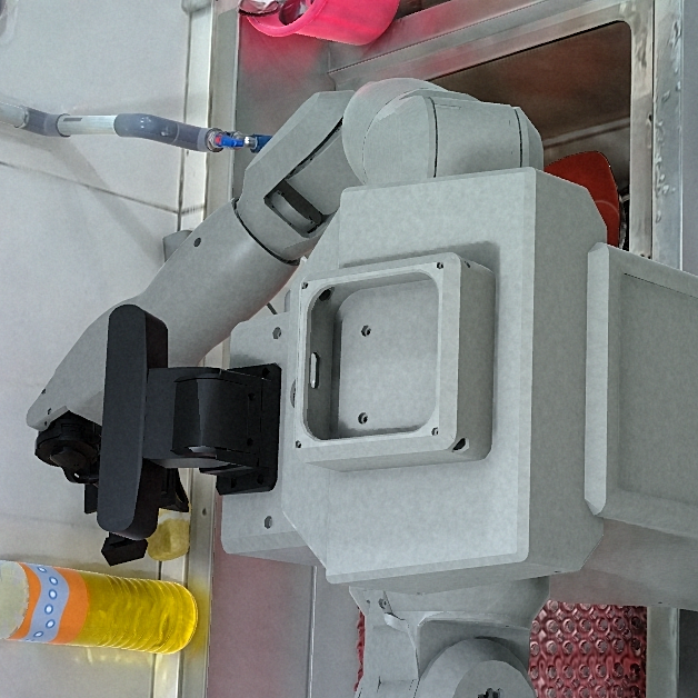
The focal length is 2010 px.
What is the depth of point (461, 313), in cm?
126.7
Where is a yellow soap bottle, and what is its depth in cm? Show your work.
Location: (51, 599)
Opposite edges: (63, 644), (71, 569)
Span in the image = √((71 - 63)² + (644 - 569)²) = 75 px
Physical span ≈ 8.3 cm
Depth = focal length × physical span / span in the image = 2010 × 8.3 / 75 = 222.4 cm
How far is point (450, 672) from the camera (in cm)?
147.4
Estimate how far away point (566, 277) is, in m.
1.320
